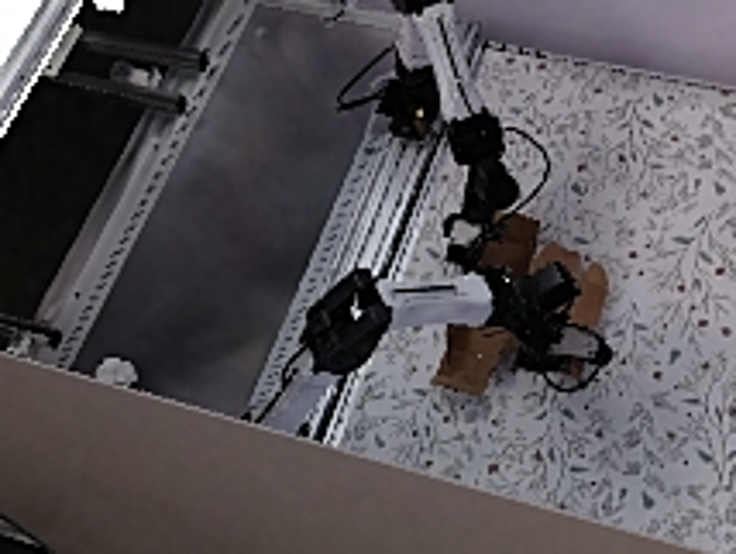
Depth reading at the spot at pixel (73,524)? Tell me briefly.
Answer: That's 1.40 meters.
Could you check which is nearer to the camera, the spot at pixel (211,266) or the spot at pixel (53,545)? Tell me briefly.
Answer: The spot at pixel (53,545) is in front.
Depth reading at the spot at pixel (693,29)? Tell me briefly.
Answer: Depth: 2.01 meters.
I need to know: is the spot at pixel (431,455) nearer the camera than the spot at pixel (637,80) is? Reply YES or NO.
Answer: YES
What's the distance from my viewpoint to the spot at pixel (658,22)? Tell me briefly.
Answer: 2.03 meters.
